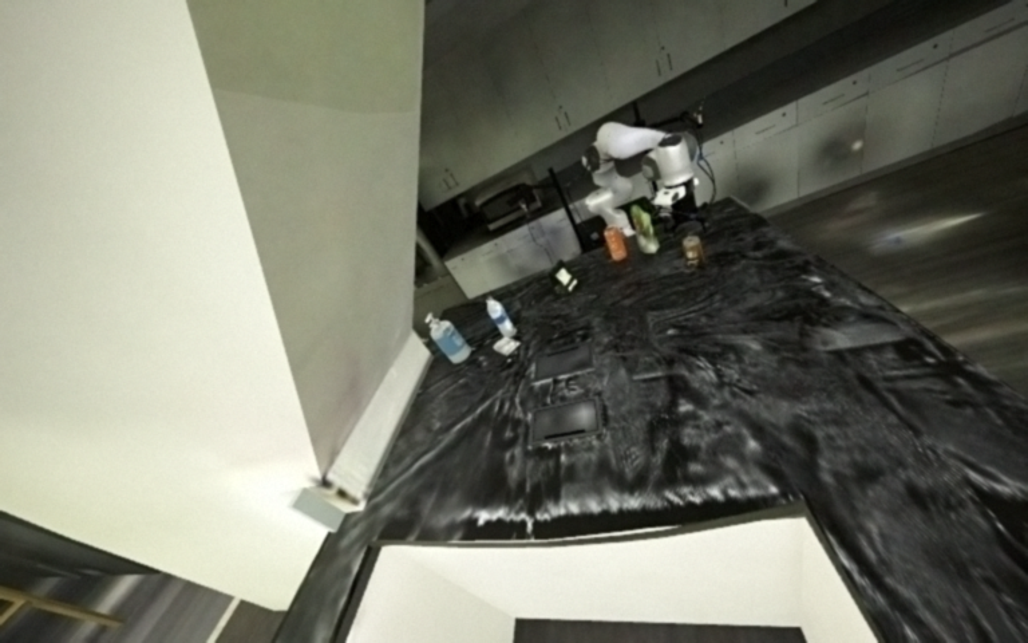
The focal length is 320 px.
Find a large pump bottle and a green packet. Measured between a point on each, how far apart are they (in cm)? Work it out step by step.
Large pump bottle: at (451, 344), depth ≈ 140.6 cm
Green packet: at (643, 236), depth ≈ 139.3 cm
Gap in the image plane ≈ 96.4 cm
Depth gap = 140.6 − 139.3 = 1.3 cm
Total distance = √(gap in the image plane² + depth gap²) = √(96.4² + 1.3²) = 96.4 cm
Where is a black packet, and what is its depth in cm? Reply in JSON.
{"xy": [564, 287], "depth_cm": 144.9}
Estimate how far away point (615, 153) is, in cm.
125.1
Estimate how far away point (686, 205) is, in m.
1.062
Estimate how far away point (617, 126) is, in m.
1.231
